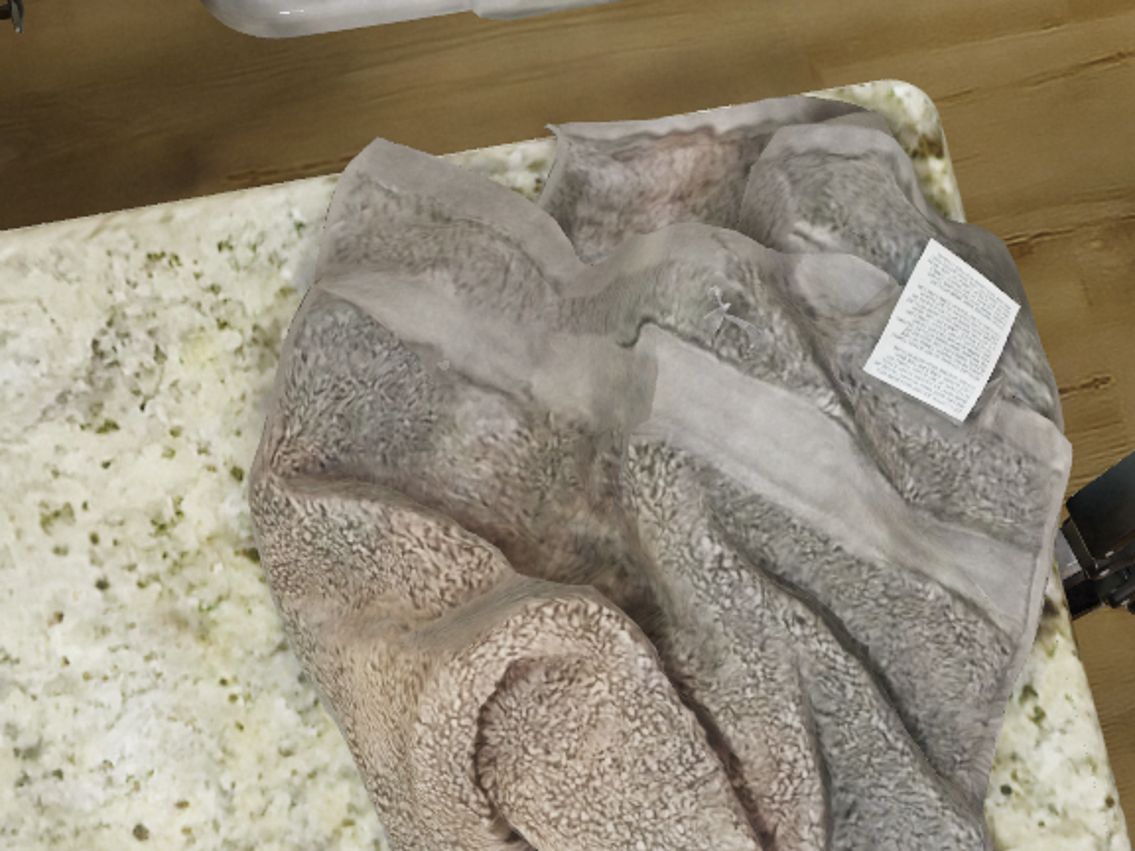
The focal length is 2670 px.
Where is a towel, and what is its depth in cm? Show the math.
Location: (818, 580)
Opposite edges: (250, 473), (1069, 473)
Size in pixels = 1069 - 250 = 819 px
Physical size ~ 30.8 cm
Distance from the camera = focal length * physical size / size in pixels = 2670 * 30.8 / 819 = 100.4 cm
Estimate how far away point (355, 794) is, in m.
0.980
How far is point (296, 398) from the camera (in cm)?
100.5
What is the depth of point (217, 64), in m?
2.047
